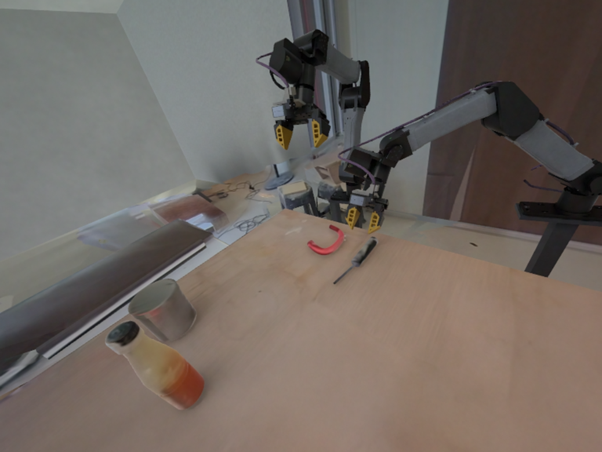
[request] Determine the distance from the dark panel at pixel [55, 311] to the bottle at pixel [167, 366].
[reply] 64.1 centimeters
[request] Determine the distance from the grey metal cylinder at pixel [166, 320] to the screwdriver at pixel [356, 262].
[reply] 47.1 centimeters
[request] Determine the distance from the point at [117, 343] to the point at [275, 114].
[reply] 51.4 centimeters
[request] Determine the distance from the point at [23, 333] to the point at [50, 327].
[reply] 6.5 centimeters
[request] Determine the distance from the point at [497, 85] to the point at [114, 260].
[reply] 129.9 centimeters
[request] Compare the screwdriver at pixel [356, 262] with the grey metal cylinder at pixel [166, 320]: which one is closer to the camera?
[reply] the grey metal cylinder
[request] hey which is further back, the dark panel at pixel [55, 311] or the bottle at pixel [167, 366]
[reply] the dark panel
